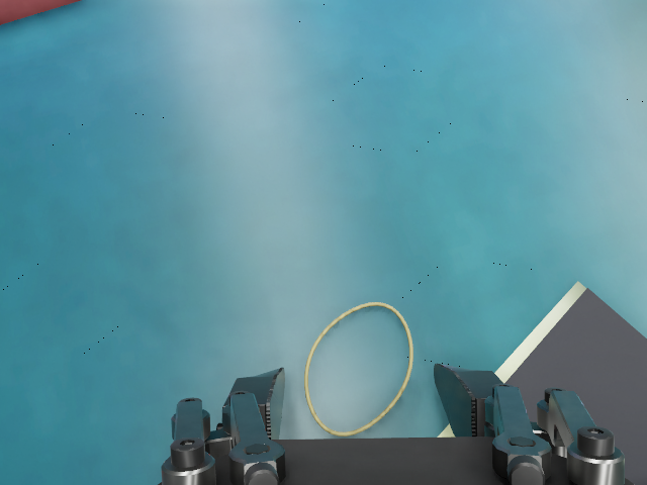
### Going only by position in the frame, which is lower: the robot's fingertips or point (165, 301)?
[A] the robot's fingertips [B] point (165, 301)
A

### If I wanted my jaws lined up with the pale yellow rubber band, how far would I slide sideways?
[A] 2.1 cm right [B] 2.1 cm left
A

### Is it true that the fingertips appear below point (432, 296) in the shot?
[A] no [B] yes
B

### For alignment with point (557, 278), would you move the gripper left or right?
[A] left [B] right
B

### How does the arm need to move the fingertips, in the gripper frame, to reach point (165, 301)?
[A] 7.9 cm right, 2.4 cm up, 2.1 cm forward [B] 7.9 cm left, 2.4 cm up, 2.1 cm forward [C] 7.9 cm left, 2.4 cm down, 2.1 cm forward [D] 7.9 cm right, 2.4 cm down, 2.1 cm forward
B

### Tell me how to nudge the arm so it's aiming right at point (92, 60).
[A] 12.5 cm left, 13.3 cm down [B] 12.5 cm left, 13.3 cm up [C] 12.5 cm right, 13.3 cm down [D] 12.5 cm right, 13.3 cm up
B

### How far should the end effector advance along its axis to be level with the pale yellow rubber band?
0.7 cm

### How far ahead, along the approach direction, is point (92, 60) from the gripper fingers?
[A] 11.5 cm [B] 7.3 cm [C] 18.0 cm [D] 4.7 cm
B

